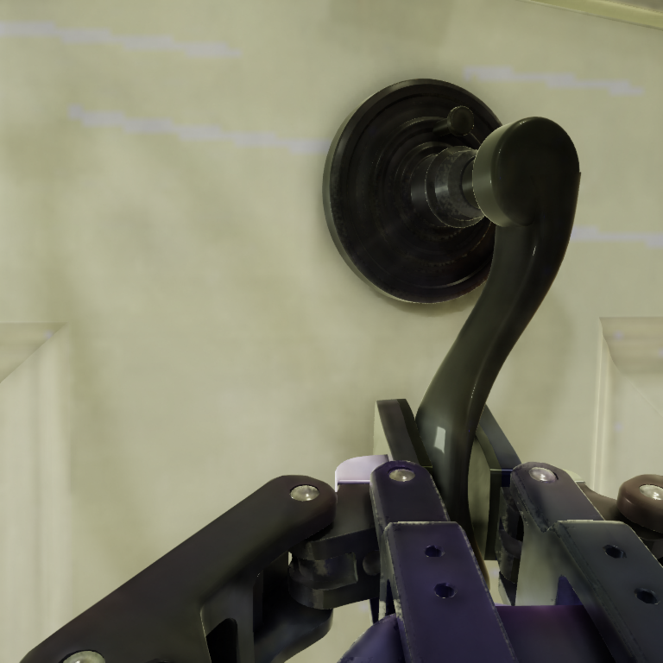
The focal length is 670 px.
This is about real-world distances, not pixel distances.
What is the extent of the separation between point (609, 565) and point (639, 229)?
17.4cm

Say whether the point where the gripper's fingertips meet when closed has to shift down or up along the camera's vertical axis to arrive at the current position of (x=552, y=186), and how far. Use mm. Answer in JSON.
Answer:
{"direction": "up", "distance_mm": 61}

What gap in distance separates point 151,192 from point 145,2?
4.7 cm

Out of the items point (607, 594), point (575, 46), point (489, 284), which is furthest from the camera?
point (575, 46)

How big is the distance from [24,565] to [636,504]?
0.150m

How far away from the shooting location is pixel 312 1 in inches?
7.28

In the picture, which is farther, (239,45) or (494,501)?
(239,45)

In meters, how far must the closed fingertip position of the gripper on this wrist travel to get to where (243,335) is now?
0.058

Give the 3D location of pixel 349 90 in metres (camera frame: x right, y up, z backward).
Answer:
(0.005, 0.069, -0.191)

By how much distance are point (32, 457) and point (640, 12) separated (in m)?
0.238

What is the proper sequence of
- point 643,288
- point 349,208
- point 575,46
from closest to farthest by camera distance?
1. point 349,208
2. point 575,46
3. point 643,288

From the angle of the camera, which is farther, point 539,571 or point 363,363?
point 363,363

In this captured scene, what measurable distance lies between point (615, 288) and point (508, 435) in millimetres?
65

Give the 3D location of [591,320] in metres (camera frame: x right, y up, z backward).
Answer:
(0.090, 0.004, -0.232)

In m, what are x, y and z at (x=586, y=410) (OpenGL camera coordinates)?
(0.089, -0.028, -0.235)

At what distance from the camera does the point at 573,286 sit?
22.8 centimetres

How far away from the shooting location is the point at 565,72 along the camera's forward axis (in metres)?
0.219

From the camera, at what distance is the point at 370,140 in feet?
0.618

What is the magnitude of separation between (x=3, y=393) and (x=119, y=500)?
4.1 cm

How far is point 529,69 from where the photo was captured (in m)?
0.213

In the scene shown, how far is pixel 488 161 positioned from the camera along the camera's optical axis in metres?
0.152

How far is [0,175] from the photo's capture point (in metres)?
0.160

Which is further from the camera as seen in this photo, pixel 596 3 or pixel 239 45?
pixel 596 3

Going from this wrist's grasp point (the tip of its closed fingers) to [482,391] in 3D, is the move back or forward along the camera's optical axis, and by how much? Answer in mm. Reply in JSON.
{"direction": "back", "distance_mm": 23}

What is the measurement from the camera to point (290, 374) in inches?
7.57

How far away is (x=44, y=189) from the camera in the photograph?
16.4 cm

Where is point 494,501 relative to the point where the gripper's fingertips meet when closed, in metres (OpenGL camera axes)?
(0.008, -0.007, 0.036)
